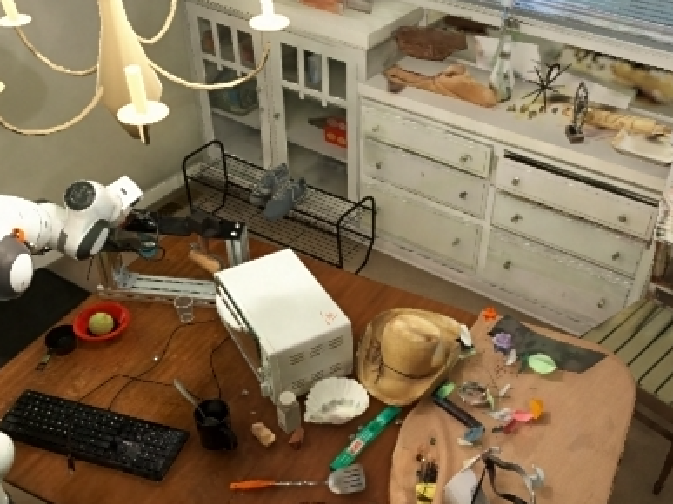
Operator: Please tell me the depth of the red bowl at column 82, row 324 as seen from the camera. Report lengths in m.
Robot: 2.04 m
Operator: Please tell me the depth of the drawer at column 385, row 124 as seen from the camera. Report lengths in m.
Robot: 3.15 m
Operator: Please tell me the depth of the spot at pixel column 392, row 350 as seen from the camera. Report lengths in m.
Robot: 1.82 m
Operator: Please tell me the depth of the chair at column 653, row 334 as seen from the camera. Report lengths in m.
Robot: 2.48 m
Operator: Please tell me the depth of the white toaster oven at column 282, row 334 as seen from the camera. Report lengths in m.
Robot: 1.75 m
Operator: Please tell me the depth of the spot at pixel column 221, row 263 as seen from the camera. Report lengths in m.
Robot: 2.01 m
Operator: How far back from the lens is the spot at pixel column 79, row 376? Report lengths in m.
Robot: 1.93 m
